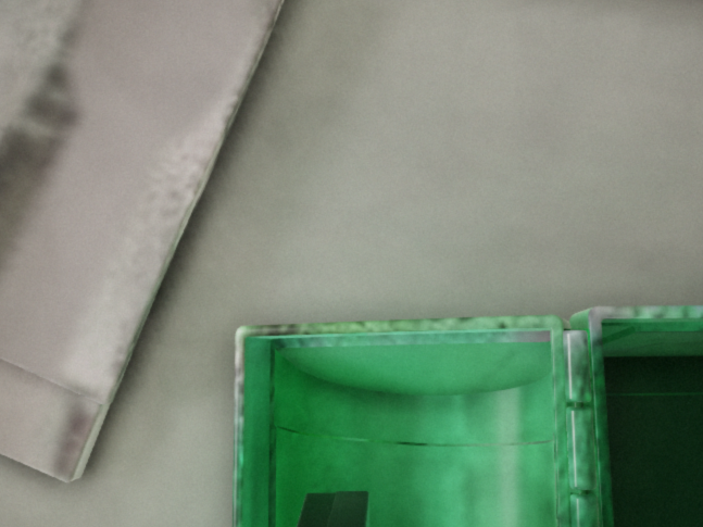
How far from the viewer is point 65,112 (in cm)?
20.1

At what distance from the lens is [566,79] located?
0.22 metres

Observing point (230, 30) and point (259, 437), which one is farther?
point (230, 30)

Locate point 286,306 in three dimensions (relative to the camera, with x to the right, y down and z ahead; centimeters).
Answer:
(-1.8, 1.2, 20.8)

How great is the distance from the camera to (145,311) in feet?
0.64

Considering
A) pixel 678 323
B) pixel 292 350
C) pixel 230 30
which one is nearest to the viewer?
pixel 678 323

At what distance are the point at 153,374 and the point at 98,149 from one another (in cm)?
6.2

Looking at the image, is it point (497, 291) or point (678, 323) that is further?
point (497, 291)

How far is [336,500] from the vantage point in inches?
5.69

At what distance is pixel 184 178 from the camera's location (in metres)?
0.20

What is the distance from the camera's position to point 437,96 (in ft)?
0.71

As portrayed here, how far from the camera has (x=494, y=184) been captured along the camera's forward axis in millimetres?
214

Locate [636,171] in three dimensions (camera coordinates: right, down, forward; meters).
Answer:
(0.083, -0.027, 0.216)

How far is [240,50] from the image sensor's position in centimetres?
20.4

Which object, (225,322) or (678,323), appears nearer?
(678,323)

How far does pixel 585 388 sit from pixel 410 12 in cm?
13.0

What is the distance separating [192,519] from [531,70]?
159 mm

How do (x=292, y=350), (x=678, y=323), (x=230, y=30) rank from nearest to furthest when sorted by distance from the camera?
(x=678, y=323)
(x=292, y=350)
(x=230, y=30)

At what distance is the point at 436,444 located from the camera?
0.621 feet

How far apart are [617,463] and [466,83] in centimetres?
11.5

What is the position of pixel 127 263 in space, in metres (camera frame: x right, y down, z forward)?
(-0.058, 0.000, 0.195)

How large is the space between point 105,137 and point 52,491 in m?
0.10

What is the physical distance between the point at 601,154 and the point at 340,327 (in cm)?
10.3
